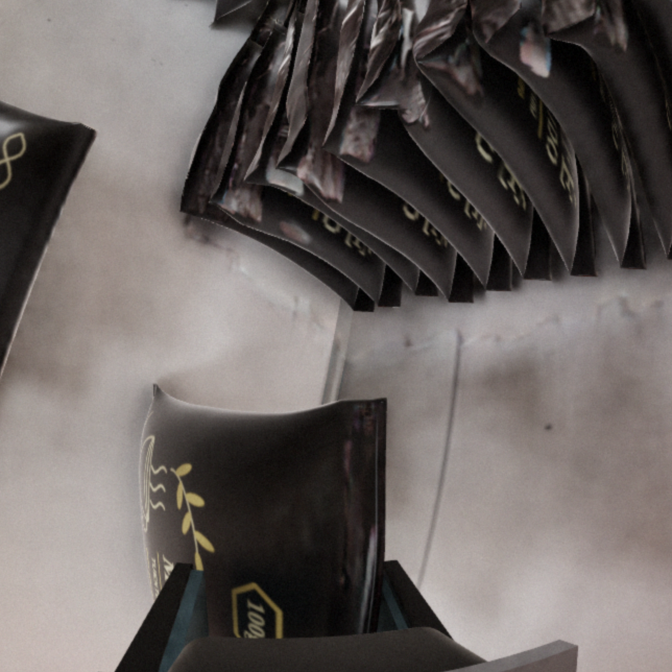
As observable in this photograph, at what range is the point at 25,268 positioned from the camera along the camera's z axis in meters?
0.081

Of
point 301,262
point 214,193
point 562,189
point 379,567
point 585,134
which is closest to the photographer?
point 379,567

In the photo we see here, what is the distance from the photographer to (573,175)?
14.1 centimetres

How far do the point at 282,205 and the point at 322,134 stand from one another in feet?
0.138

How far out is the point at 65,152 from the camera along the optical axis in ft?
0.285

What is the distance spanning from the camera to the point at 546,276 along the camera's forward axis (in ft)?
0.539

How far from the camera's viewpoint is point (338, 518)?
0.081m

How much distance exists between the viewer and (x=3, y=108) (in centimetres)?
6.9

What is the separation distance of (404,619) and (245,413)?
0.063m

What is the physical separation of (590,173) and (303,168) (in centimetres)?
9.5

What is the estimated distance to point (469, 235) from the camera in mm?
165

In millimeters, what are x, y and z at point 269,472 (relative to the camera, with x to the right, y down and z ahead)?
(-14, 30, 91)

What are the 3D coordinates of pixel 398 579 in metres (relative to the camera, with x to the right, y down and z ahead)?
(0.016, 0.056, 0.090)

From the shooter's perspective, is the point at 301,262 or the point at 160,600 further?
the point at 301,262

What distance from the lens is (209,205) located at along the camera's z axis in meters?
0.176

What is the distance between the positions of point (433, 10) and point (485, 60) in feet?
0.065

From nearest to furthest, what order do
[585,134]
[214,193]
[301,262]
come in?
1. [585,134]
2. [214,193]
3. [301,262]

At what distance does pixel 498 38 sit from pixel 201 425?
0.125m

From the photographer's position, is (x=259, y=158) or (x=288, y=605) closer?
(x=288, y=605)

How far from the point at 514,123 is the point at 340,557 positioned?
12.0 cm

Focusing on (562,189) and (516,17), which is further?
(562,189)

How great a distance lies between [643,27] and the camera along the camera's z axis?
0.233 ft

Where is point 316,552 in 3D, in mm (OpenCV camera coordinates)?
(-3, 44, 81)
